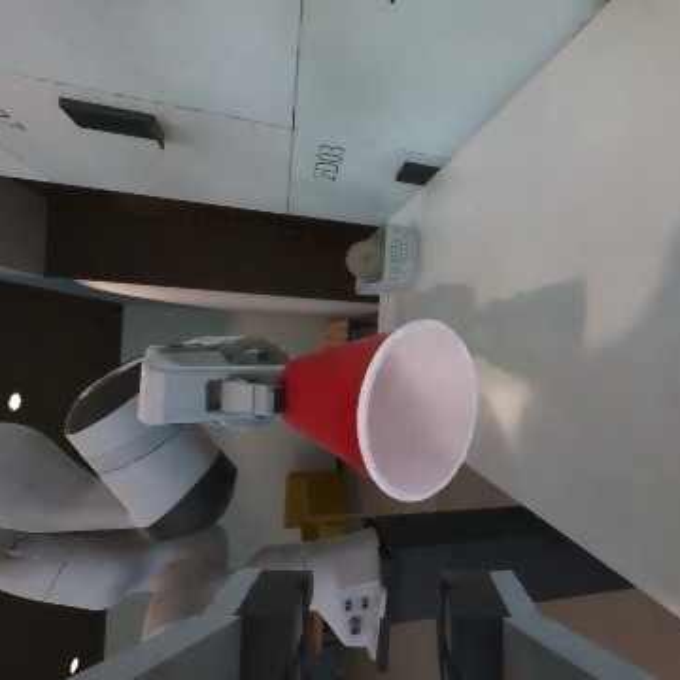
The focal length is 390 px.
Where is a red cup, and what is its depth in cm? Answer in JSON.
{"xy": [407, 418], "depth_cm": 26.9}
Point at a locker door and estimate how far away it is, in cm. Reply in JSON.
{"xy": [199, 148], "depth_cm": 58.5}
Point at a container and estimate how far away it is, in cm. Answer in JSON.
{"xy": [403, 280], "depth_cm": 66.1}
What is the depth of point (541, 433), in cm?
33.6
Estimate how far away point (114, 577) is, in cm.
61.2
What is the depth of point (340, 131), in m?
0.515
